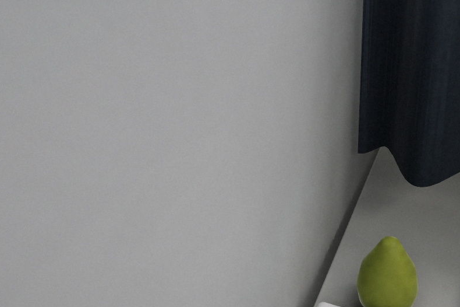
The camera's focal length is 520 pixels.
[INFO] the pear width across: 31 millimetres
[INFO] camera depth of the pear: 237 millimetres
